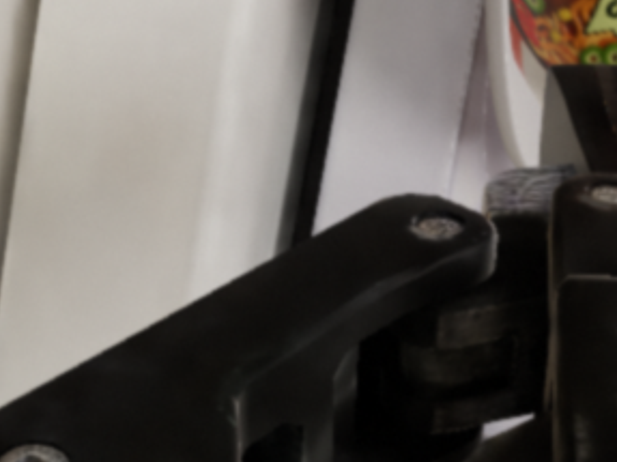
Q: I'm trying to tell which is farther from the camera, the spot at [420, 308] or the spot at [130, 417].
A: the spot at [420, 308]
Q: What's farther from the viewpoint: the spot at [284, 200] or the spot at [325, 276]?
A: the spot at [284, 200]
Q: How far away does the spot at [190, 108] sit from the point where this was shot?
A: roughly 10.9 inches
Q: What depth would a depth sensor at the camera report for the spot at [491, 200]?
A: roughly 5.4 inches
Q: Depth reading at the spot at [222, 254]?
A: roughly 11.4 inches
